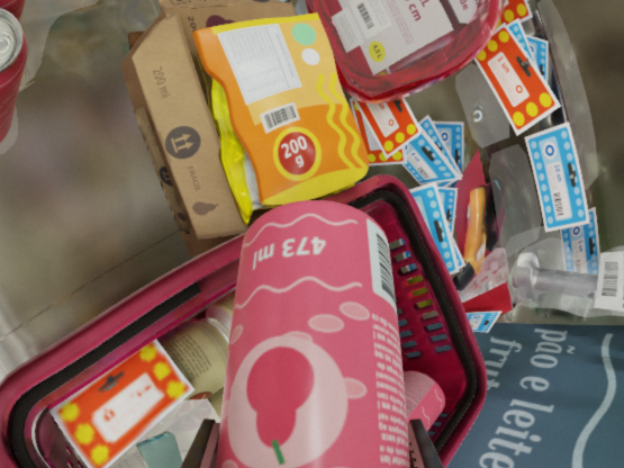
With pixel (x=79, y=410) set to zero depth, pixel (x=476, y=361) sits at 8.9 inches.
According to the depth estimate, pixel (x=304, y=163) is 12.7 inches from the camera.
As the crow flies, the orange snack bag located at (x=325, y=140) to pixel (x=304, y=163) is 1.1 inches.
